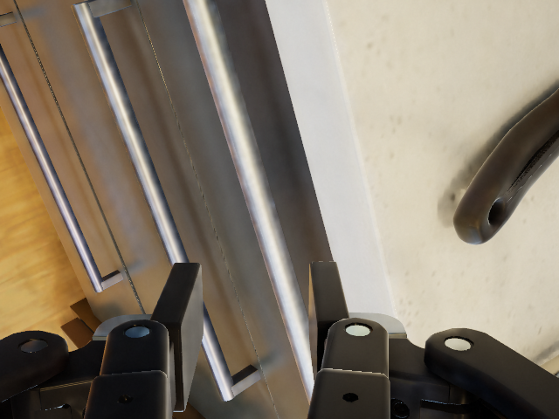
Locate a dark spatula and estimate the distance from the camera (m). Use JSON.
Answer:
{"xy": [500, 169], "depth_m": 0.288}

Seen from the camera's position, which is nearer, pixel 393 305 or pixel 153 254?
pixel 393 305

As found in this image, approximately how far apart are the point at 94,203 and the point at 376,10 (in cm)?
55.8

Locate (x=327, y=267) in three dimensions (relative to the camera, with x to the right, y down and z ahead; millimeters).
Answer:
(12, 15, 163)

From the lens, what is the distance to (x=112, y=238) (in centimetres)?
75.4

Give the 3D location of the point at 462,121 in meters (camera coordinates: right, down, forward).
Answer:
(0.084, -0.040, 0.294)

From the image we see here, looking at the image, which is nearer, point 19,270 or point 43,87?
point 43,87

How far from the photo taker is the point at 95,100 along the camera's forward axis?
577 mm

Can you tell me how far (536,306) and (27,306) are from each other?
3.138 feet

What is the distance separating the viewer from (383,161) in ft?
0.89

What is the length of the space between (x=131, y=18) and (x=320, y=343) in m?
0.36

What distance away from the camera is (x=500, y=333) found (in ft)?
1.13

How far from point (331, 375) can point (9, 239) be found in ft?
3.52

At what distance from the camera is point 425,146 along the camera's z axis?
0.28 metres

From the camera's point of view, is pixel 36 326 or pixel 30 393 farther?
pixel 36 326

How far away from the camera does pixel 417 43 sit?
268mm

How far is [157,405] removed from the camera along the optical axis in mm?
95

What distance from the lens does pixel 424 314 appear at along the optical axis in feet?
1.00
